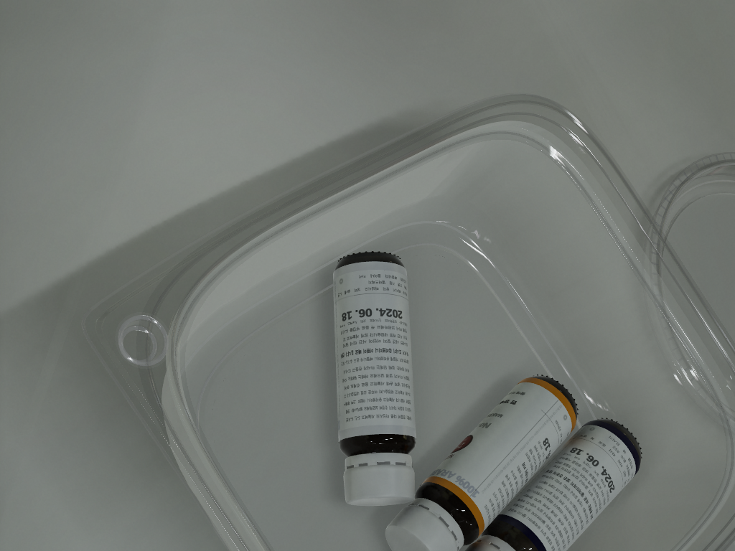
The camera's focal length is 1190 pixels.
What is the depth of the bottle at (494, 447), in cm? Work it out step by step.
True span ≈ 2.4 cm
Endpoints: (474, 428), (528, 480)
Span in the image = √((528 - 474)² + (480 - 428)²) = 75 px
Distance from the camera = focal length × true span / span in the image = 1190 × 2.4 / 75 = 38.1 cm
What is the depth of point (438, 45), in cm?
44.7
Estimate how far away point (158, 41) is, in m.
0.392
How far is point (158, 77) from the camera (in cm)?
38.8
